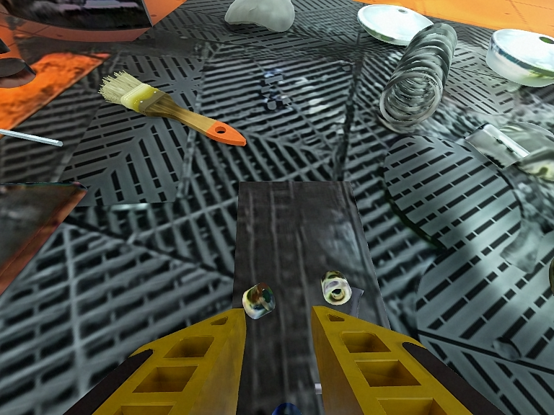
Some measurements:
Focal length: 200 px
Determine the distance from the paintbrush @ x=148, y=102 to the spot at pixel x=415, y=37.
about 354 millimeters
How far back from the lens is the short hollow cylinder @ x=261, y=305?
about 117 millimeters
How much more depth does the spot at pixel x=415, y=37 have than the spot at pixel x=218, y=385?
about 218 millimeters
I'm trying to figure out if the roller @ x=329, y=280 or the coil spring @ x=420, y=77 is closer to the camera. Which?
the roller
